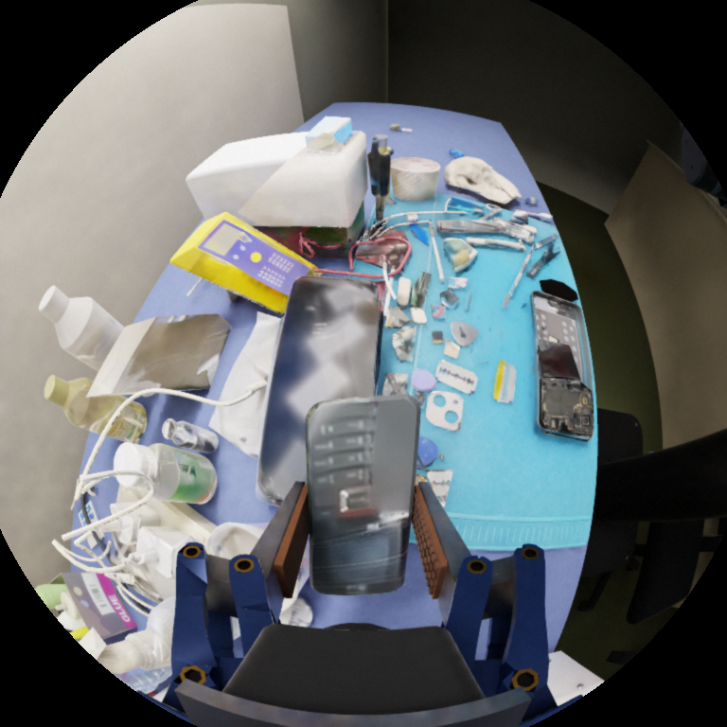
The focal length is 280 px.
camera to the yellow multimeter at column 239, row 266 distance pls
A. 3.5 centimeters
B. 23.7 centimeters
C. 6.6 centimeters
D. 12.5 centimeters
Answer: B.
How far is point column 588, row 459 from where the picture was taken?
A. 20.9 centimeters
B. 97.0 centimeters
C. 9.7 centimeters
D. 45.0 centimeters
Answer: A.
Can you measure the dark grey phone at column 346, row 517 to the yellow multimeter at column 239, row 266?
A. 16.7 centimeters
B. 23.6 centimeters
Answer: B.
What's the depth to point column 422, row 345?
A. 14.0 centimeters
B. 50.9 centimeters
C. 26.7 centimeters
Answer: C.
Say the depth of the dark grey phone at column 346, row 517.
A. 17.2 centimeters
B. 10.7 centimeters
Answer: B.
